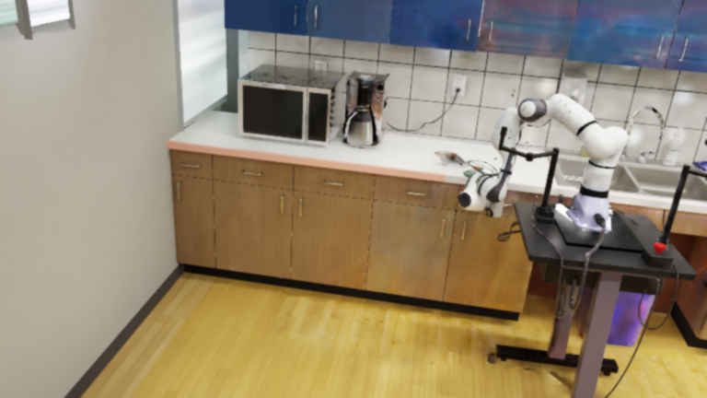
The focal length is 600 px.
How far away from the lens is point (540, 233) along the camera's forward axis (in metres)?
2.461

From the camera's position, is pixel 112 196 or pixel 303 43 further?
pixel 303 43

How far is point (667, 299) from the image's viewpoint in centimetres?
352.9

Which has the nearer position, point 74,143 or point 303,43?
point 74,143

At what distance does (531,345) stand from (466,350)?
0.370 meters

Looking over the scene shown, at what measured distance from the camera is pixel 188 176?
129.51 inches

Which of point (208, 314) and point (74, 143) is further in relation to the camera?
point (208, 314)

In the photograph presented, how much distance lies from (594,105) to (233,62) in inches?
86.57

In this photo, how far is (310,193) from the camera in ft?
10.513

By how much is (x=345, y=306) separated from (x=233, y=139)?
3.672 ft

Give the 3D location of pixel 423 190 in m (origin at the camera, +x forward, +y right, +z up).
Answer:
(3.091, 0.355, 0.045)

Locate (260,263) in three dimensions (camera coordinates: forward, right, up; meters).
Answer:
(3.431, -0.530, -0.368)

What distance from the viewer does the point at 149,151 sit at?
9.902ft

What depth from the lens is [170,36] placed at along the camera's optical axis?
3.089 metres

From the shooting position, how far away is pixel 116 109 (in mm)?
2660

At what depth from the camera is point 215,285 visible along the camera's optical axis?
3531 millimetres

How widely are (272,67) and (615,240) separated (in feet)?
6.765
